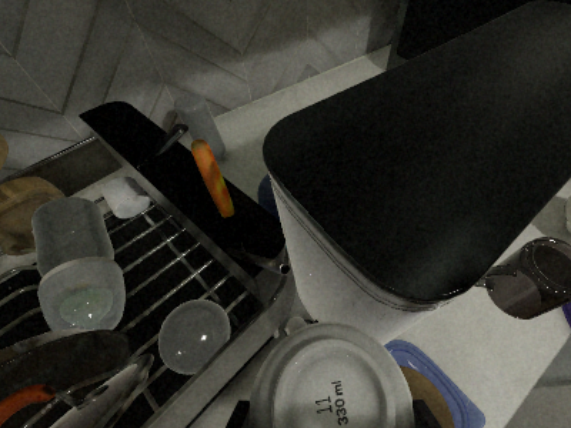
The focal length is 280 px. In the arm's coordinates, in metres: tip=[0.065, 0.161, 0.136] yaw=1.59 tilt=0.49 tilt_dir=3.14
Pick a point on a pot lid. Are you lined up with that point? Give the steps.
Pot lid: at (82, 417)
Where the gripper would land: (322, 406)
Offset right in the picture ≈ -0.160 m
Offset up in the picture ≈ -0.006 m
Picture right, in the arm's axes = (cos(yaw), sin(yaw)) = (cos(1.59), sin(1.59)) = (-0.019, 1.000)
Picture up, in the arm's axes = (-sin(yaw), cos(yaw)) = (-1.000, -0.019)
Move = offset right · picture right + offset up · picture up = -0.160 · (-0.019, 1.000) + (-0.006) · (-1.000, -0.019) = (0.009, -0.160) m
Goal = tip + move = (0.065, 0.161) + (0.009, -0.160) = (0.074, 0.001) m
Distance to move = √(0.009² + (-0.160)²) = 0.160 m
Lined up (within 0.02 m)? 0.160 ≥ 0.02, so no
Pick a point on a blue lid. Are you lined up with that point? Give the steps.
Blue lid: at (428, 368)
Where the gripper would land: (322, 406)
Offset right in the picture ≈ 0.119 m
Offset up in the picture ≈ 0.033 m
Picture right, in the arm's axes = (cos(yaw), sin(yaw)) = (cos(1.59), sin(1.59)) = (-0.019, 1.000)
Picture up, in the arm's axes = (-sin(yaw), cos(yaw)) = (-1.000, -0.019)
Move = offset right · picture right + offset up · picture up = 0.119 · (-0.019, 1.000) + 0.033 · (-1.000, -0.019) = (-0.035, 0.118) m
Goal = tip + move = (0.065, 0.161) + (-0.035, 0.118) = (0.030, 0.279) m
Distance to move = √((-0.035)² + 0.118²) = 0.123 m
Lined up (within 0.02 m)? 0.123 ≥ 0.02, so no
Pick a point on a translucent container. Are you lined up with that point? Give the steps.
Translucent container: at (67, 261)
Where the gripper would land: (322, 406)
Offset right in the picture ≈ -0.240 m
Offset up in the picture ≈ 0.109 m
Picture right, in the arm's axes = (cos(yaw), sin(yaw)) = (cos(1.59), sin(1.59)) = (-0.019, 1.000)
Picture up, in the arm's axes = (-sin(yaw), cos(yaw)) = (-1.000, -0.019)
Move = offset right · picture right + offset up · picture up = -0.240 · (-0.019, 1.000) + 0.109 · (-1.000, -0.019) = (-0.104, -0.242) m
Goal = tip + move = (0.065, 0.161) + (-0.104, -0.242) = (-0.039, -0.081) m
Distance to move = √((-0.104)² + (-0.242)²) = 0.263 m
Lined up (within 0.02 m)? 0.263 ≥ 0.02, so no
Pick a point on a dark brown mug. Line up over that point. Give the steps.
Dark brown mug: at (556, 266)
Where the gripper would land: (322, 406)
Offset right in the picture ≈ 0.249 m
Offset up in the picture ≈ 0.121 m
Picture right, in the arm's axes = (cos(yaw), sin(yaw)) = (cos(1.59), sin(1.59)) = (-0.019, 1.000)
Picture up, in the arm's axes = (-sin(yaw), cos(yaw)) = (-1.000, -0.019)
Move = offset right · picture right + offset up · picture up = 0.249 · (-0.019, 1.000) + 0.121 · (-1.000, -0.019) = (-0.126, 0.247) m
Goal = tip + move = (0.065, 0.161) + (-0.126, 0.247) = (-0.061, 0.408) m
Distance to move = √((-0.126)² + 0.247²) = 0.277 m
Lined up before the move (within 0.02 m)? 0.277 ≥ 0.02, so no
